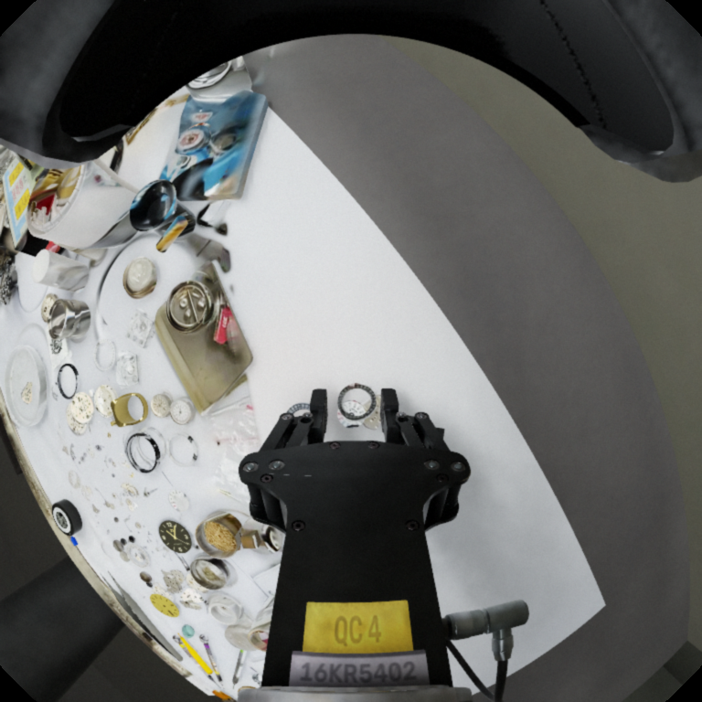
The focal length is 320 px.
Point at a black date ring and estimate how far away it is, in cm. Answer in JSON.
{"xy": [365, 417], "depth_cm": 19.1}
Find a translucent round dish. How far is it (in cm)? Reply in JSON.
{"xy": [21, 365], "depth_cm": 19.8}
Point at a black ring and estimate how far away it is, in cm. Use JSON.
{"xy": [151, 441], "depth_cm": 19.5}
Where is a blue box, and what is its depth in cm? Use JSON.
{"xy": [225, 158], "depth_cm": 19.5}
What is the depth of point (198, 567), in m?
0.191
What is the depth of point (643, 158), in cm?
1.0
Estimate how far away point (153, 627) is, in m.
0.188
